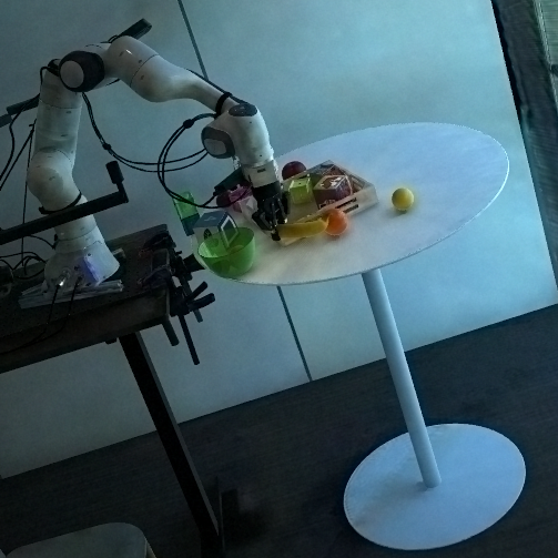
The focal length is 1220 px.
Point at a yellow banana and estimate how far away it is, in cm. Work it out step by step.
Pixel: (295, 229)
Edges: (278, 233), (328, 223)
Size in pixels = sqrt((328 - 278)**2 + (233 - 223)**2) = 51 px
True size ~ 12.9 cm
Depth = focal length * true size / size in pixels = 1220 * 12.9 / 51 = 308.6 cm
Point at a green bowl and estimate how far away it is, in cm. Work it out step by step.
Pixel: (221, 257)
Edges: (206, 264), (254, 241)
Size in pixels = sqrt((254 - 206)**2 + (264 - 241)**2) = 53 px
True size ~ 13.7 cm
Depth = focal length * true size / size in pixels = 1220 * 13.7 / 53 = 315.4 cm
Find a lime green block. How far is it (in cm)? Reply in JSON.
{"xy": [300, 189], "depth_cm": 344.0}
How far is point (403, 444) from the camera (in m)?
4.135
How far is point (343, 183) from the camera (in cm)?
333.6
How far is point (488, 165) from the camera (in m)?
3.371
